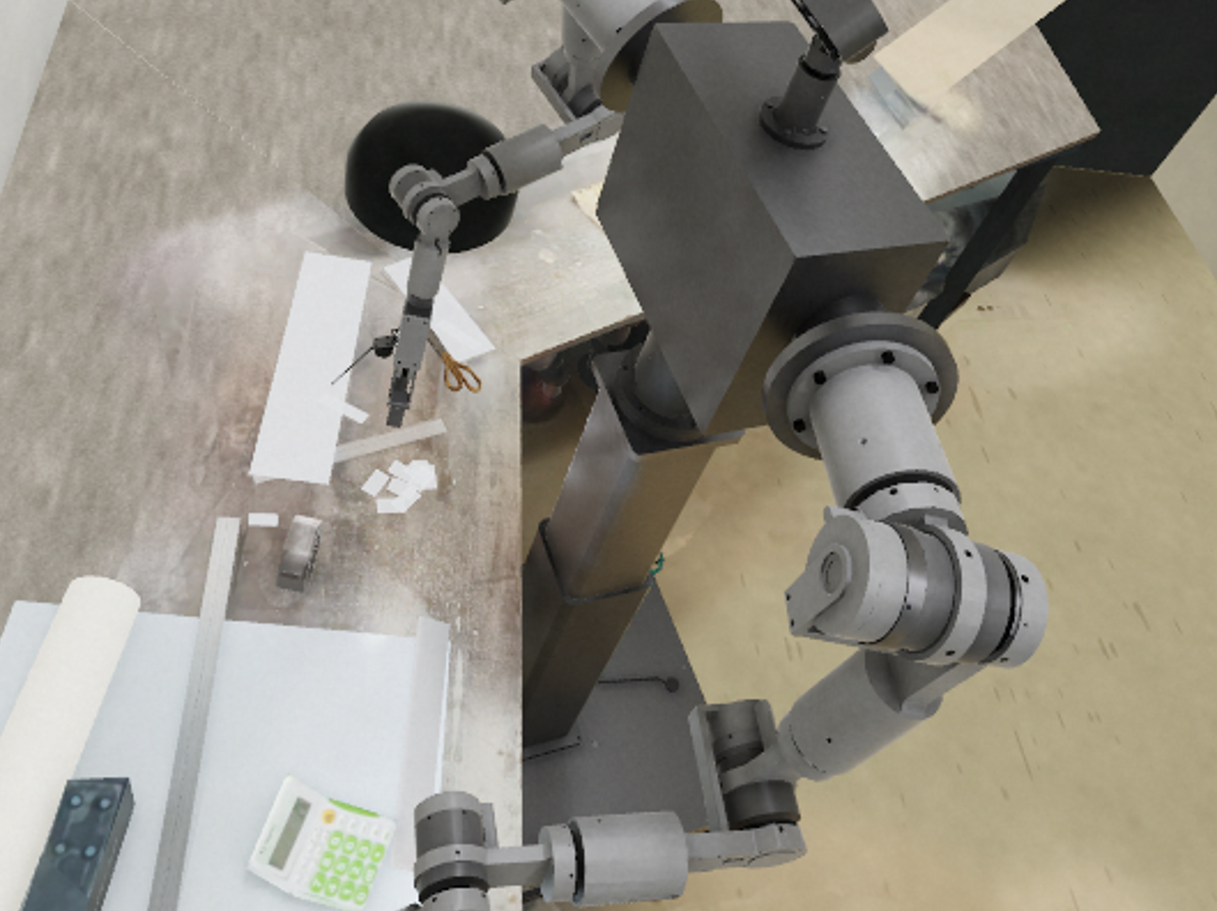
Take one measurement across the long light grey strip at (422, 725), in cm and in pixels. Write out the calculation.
Actual size ≈ 31.9 cm
Opposite edges: (406, 869), (435, 621)
Size in the image = √((435 − 406)² + (869 − 621)²) = 250 px
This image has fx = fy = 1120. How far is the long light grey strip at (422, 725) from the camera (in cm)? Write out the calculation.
Depth = focal length × actual size ÷ size in the image = 1120 × 31.9 ÷ 250 = 142.9 cm
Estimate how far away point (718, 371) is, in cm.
105.9
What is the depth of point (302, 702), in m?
1.456
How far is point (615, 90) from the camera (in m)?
1.233
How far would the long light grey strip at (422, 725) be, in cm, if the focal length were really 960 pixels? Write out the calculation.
Depth = focal length × actual size ÷ size in the image = 960 × 31.9 ÷ 250 = 122.5 cm
